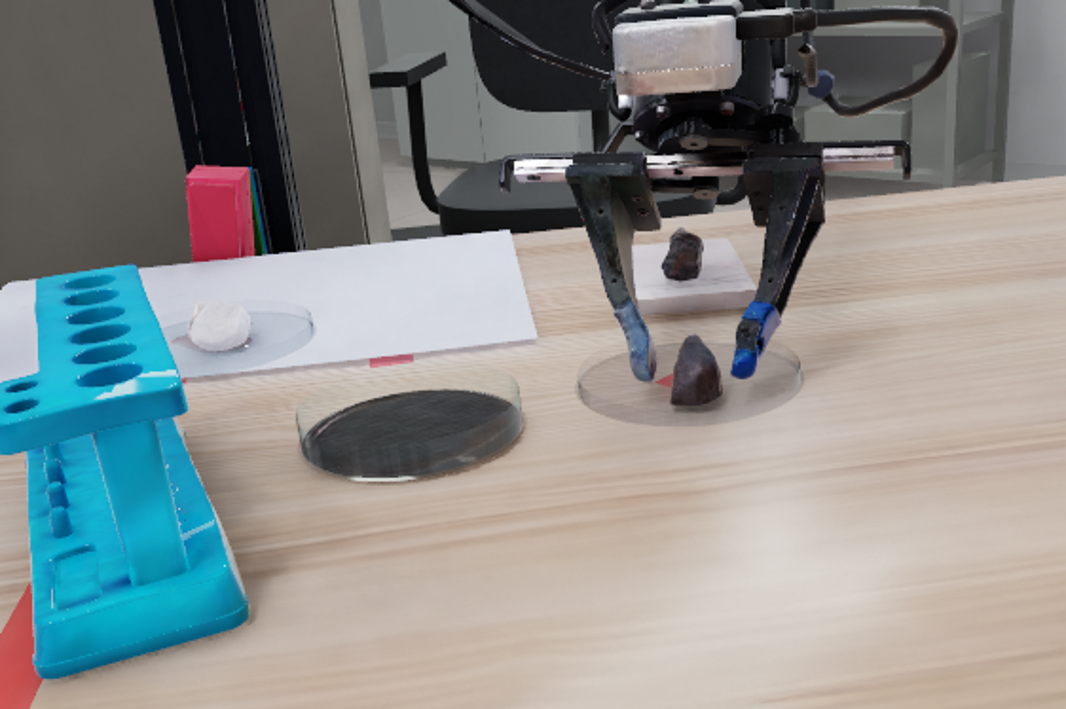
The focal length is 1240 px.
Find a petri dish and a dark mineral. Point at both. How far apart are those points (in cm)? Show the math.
Petri dish: at (420, 421), depth ≈ 48.9 cm
Dark mineral: at (683, 247), depth ≈ 61.4 cm
Offset in the image plane ≈ 14.2 cm
Depth offset = 61.4 - 48.9 = 12.5 cm
Straight-line distance = √(offset in the image plane² + depth offset²) = √(14.2² + 12.5²) = 18.9 cm
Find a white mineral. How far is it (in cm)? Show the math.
Pixel: (213, 327)
Edges: (195, 318), (246, 335)
Span in the image = √((246 - 195)² + (335 - 318)²) = 54 px
Real span ≈ 2.4 cm
Depth = focal length × real span / span in the image = 1240 × 2.4 / 54 = 55.1 cm
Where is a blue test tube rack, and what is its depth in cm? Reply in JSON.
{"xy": [90, 429], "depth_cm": 33.4}
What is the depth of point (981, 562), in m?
0.367
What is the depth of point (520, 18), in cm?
232.8
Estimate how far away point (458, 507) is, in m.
0.425
